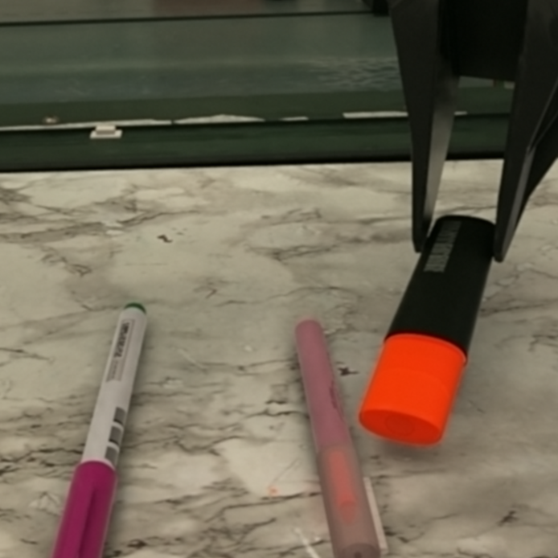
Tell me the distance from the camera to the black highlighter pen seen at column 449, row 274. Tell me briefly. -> About 12.0 inches.
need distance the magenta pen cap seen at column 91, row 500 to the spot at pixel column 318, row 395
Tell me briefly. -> Close to 3.2 inches.
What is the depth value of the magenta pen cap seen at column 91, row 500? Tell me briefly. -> 9.3 inches or so.
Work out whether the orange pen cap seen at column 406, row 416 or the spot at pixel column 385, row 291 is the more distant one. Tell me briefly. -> The spot at pixel column 385, row 291 is more distant.
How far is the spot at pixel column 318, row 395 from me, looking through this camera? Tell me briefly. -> About 11.1 inches from the camera.
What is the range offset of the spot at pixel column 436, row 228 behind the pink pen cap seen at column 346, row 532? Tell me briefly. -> Depth difference is 4.1 inches.
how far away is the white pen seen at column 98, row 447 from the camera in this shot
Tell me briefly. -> 10.1 inches.
